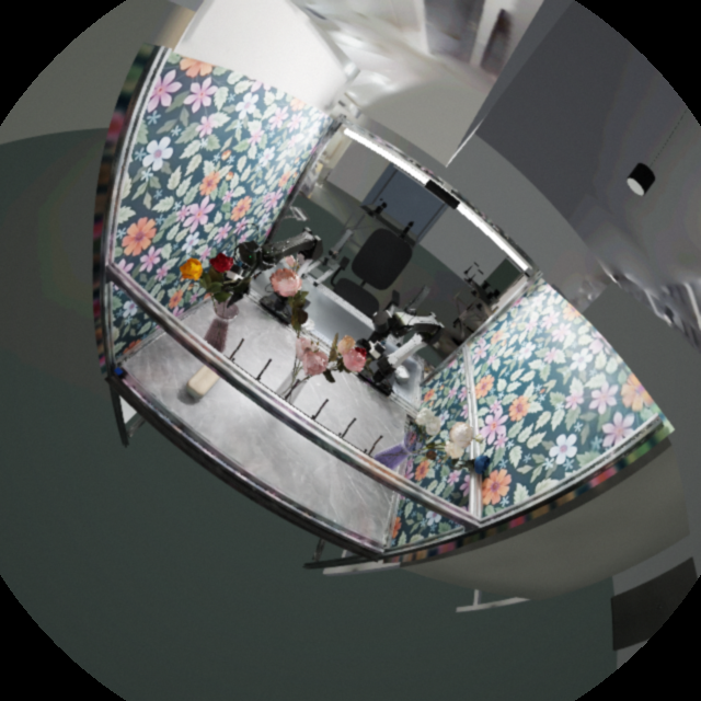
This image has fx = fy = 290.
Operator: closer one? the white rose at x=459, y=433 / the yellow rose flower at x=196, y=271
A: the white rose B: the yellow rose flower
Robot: B
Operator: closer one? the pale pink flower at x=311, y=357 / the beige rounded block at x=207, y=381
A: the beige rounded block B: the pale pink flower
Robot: B
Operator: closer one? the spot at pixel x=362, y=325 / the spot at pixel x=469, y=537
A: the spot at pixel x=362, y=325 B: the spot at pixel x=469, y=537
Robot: B
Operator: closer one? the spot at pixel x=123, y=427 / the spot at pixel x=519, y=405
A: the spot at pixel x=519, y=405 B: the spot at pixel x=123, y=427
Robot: A
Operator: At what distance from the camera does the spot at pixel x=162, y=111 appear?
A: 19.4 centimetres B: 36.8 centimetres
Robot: B
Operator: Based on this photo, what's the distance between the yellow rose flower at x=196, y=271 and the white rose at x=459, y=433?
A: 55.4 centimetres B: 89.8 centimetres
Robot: B
